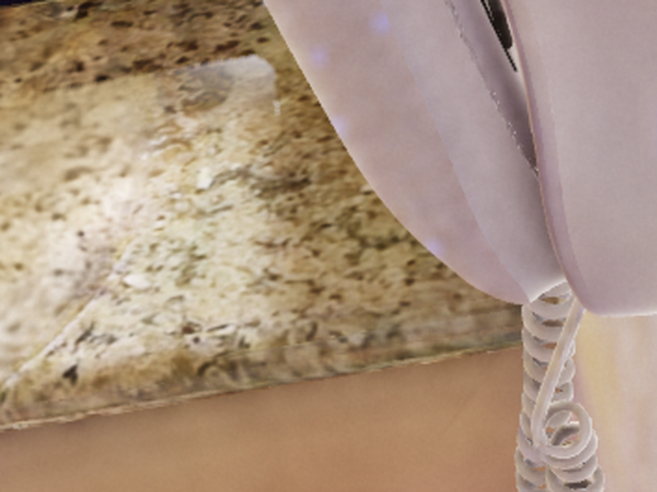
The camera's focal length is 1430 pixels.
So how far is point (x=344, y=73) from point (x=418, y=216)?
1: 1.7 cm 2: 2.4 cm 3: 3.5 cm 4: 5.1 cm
3
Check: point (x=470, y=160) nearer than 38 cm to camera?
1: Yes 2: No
1
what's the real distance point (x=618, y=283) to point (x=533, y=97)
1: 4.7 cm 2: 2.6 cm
1
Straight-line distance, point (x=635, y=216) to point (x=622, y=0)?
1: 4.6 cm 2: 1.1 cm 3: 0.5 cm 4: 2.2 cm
1
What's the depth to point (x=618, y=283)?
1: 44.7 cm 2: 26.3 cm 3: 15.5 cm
2
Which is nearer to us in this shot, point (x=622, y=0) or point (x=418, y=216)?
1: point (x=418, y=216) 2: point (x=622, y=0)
2
